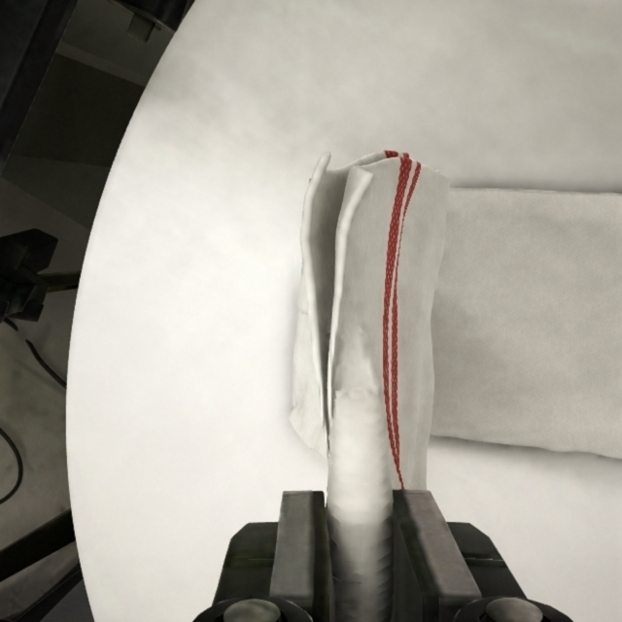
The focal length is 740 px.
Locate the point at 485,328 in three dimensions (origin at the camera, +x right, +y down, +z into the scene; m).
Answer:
(0.097, 0.010, 0.411)

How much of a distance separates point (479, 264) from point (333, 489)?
1.046ft

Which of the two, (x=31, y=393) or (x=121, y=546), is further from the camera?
(x=31, y=393)

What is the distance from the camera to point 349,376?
0.115m

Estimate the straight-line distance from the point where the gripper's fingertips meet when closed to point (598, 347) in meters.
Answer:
0.322

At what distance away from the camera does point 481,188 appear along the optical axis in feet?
1.330

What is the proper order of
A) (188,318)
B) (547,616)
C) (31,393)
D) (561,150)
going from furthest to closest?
(31,393) > (188,318) > (561,150) > (547,616)

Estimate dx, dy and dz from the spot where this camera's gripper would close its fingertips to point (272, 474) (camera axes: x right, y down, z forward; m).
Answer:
(-0.031, 0.063, 0.339)

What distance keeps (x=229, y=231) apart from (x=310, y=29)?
12.4 centimetres

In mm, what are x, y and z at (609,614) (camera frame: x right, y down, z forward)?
(171, 174, 422)

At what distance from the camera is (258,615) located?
0.069 meters

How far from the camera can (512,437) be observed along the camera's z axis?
0.415 m

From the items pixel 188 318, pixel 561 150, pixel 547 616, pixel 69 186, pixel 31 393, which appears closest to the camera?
pixel 547 616

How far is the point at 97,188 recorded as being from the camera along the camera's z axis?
3.717 feet

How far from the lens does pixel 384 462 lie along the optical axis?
0.344 feet

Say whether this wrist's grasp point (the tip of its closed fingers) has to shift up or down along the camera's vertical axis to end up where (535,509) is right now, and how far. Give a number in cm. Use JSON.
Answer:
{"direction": "down", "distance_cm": 7.6}

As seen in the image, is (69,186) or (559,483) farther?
(69,186)

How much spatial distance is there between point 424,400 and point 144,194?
10.04 inches

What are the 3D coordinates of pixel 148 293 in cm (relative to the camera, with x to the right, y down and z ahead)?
(-10.1, -1.1, 45.7)

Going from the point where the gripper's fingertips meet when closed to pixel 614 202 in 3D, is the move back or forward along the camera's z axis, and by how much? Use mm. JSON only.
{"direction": "forward", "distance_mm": 270}

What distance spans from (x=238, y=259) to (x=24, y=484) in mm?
1093

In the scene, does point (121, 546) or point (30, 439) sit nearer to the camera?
point (121, 546)

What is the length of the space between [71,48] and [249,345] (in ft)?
1.111

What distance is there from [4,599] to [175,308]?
1.200 m

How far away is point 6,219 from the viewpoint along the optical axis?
1296 millimetres

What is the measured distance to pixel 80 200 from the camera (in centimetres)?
114.1

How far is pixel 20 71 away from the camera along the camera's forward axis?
39.4 cm
